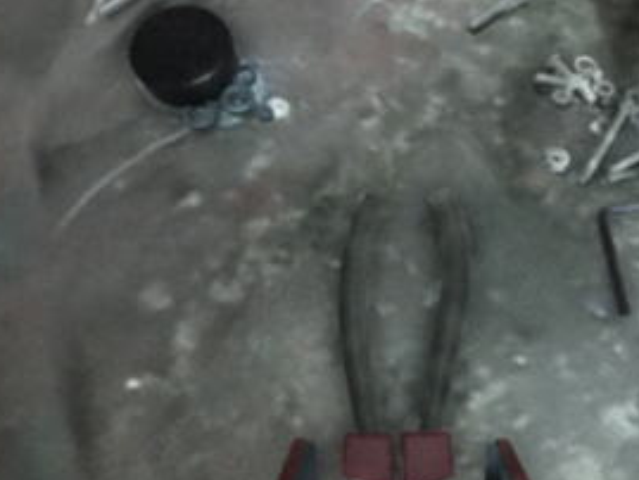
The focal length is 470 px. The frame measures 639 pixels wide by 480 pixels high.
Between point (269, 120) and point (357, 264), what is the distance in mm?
86

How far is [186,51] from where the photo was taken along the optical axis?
0.23m

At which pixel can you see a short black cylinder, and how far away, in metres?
(172, 39), 0.236 metres

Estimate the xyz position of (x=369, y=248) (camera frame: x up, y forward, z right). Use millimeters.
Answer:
(-5, 194, 26)

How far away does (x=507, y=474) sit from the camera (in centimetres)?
13.0

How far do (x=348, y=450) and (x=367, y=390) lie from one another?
22mm

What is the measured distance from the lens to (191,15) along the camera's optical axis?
0.24 meters

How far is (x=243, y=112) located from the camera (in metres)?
0.23

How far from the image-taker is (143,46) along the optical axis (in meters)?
0.24

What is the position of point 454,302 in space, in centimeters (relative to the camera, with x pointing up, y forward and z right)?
(-2.6, 17.7, 5.8)

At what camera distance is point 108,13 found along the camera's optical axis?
0.27 meters

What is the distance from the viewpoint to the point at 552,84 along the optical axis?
8.50 inches

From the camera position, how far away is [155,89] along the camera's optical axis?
0.757 ft
